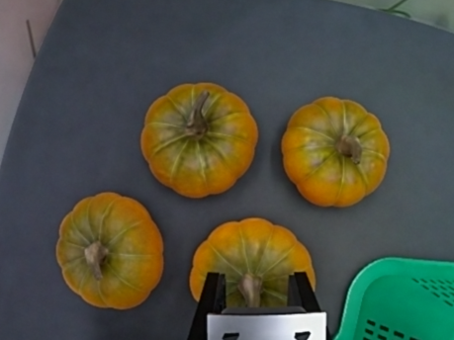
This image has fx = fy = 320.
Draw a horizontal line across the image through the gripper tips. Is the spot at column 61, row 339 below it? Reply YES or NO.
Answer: YES.
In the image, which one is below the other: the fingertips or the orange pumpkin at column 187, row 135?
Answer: The fingertips.
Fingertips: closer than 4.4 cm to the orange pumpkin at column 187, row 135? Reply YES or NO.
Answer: NO.
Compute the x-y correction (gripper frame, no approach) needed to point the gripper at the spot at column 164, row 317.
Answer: 6.9 cm to the left, 5.7 cm down.
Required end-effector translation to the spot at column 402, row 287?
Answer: 10.4 cm to the right, 2.2 cm down, 3.0 cm forward.
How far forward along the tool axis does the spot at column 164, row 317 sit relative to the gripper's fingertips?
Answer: About 4.8 cm.
